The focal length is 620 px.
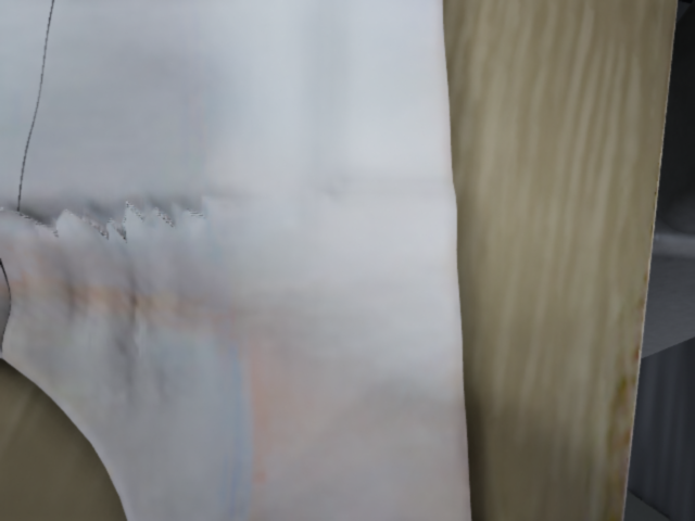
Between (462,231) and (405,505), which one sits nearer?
(405,505)

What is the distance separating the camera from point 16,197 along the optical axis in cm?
12.6

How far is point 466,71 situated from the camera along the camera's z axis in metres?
0.155

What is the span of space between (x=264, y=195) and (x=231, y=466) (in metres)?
0.054

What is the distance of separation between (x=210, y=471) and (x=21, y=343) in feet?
0.142

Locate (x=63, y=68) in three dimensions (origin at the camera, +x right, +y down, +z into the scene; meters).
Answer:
(-0.062, -0.042, 0.136)

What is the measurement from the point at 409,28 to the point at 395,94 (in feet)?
0.065

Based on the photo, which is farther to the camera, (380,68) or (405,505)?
(380,68)

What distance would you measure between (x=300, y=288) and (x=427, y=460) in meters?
0.042

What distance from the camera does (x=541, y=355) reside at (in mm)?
132

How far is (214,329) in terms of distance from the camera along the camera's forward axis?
124 millimetres

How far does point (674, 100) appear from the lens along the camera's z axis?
289 millimetres

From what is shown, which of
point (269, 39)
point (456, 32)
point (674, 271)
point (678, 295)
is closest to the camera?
point (269, 39)

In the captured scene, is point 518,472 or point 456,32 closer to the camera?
point 518,472

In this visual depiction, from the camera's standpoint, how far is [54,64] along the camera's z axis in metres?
0.136

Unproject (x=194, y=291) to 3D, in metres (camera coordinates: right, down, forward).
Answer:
(-0.031, 0.006, 0.125)

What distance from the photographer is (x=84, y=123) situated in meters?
0.132

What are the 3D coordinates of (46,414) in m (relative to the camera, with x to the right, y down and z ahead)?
(-0.060, 0.031, 0.124)

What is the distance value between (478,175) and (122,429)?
0.094m

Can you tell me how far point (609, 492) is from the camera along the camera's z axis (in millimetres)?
123

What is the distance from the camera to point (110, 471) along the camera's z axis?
0.385ft

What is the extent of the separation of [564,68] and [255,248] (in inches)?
3.60

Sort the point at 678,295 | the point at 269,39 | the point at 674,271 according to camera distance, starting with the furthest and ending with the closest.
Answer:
1. the point at 678,295
2. the point at 674,271
3. the point at 269,39
